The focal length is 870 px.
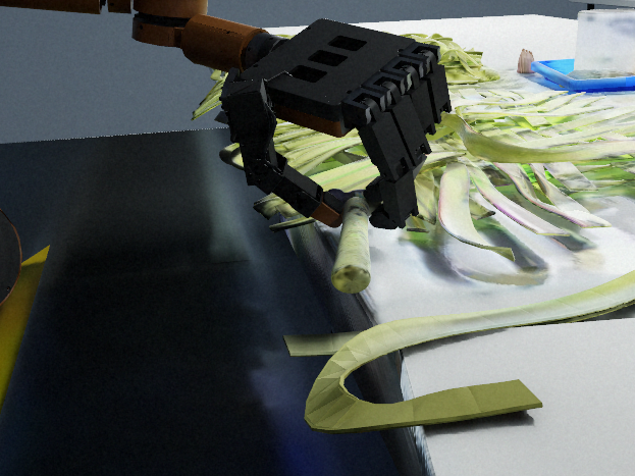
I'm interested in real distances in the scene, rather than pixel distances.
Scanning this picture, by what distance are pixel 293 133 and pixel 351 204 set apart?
32.7cm

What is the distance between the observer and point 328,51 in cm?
80.1

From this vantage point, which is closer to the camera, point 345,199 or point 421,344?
point 421,344

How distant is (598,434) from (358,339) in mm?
164

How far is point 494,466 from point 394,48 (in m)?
0.454

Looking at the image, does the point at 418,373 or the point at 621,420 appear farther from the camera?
the point at 418,373

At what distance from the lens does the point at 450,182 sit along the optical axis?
34.20 inches

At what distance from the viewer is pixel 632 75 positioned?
164.5 cm

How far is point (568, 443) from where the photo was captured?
44.9 centimetres

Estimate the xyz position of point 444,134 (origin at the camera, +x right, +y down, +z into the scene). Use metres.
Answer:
(0.169, -0.138, 1.147)

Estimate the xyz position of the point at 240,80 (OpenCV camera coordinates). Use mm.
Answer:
(-70, -143, 783)

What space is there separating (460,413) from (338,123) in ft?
1.106

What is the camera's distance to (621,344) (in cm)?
55.6

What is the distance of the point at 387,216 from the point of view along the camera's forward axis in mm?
784

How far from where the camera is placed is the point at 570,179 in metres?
0.923

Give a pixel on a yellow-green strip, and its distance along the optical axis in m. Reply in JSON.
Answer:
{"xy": [354, 412], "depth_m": 0.488}

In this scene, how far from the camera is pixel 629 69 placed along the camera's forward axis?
168.5 centimetres

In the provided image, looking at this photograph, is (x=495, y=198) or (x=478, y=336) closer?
(x=478, y=336)
